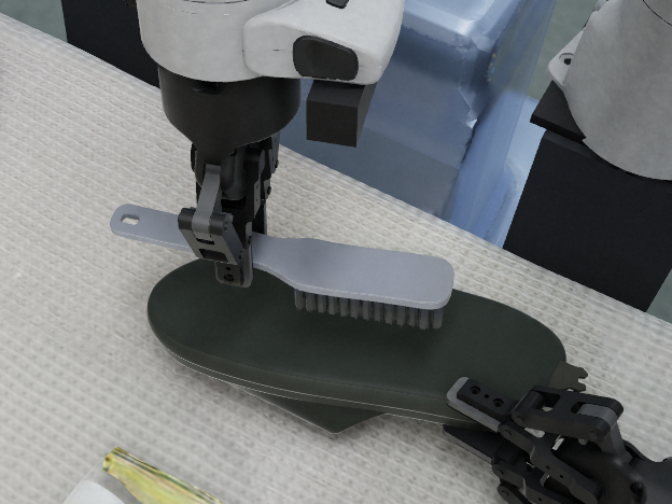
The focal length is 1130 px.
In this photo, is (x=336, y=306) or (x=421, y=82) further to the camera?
(x=421, y=82)

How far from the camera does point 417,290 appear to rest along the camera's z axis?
66.5 cm

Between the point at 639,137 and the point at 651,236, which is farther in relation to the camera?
the point at 651,236

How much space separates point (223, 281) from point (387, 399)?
0.425ft

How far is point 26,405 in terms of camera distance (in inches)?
29.97

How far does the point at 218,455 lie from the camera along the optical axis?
0.754 meters

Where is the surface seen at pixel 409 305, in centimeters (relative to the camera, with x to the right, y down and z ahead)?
(4.3, 3.1, 66.3)

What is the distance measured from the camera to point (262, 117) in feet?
1.875

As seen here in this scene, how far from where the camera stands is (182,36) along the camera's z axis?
20.66 inches

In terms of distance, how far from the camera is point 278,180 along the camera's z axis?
2.904 ft

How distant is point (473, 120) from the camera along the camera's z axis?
1.021 meters

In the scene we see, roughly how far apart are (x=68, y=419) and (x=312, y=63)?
347 millimetres

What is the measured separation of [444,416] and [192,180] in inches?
11.46

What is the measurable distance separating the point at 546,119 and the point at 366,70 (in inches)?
17.07

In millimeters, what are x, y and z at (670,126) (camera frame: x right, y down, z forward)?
(256, -97, 879)

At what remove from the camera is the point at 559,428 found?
0.650 m

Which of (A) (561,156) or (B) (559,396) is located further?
(A) (561,156)

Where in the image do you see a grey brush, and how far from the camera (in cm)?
(317,280), 67.3 cm
